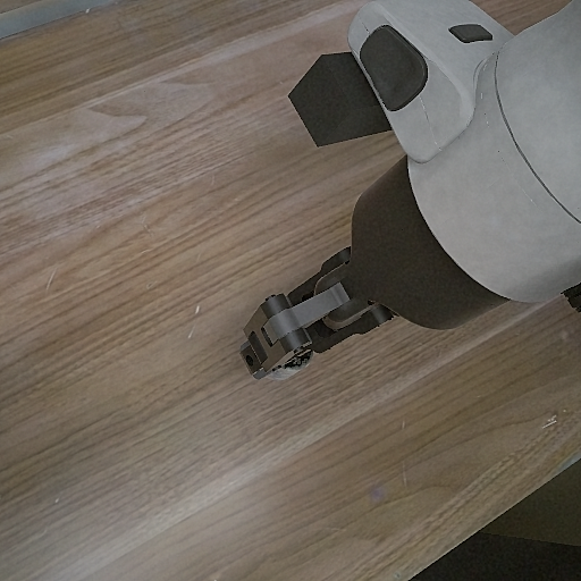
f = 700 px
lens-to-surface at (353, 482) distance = 18.4 inches
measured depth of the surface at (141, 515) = 17.0 inches
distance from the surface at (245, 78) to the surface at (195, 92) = 1.6 inches
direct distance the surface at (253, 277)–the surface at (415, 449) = 6.5 inches
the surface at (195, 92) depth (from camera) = 20.3 inches
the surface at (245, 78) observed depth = 20.8 inches
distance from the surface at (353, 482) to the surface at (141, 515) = 5.5 inches
